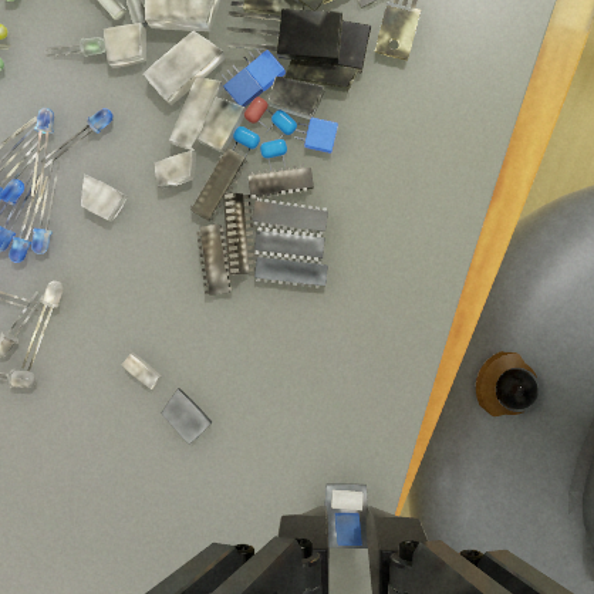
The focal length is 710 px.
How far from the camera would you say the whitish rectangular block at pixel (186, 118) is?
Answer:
Approximately 239 mm.
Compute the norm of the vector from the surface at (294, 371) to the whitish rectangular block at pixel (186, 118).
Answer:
Approximately 95 mm.
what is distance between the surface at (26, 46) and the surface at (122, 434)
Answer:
Approximately 142 mm.
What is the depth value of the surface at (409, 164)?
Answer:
Approximately 243 mm.
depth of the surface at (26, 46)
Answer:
Approximately 248 mm.
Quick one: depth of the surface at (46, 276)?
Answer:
Approximately 249 mm.
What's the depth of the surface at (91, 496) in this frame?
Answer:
Approximately 250 mm.
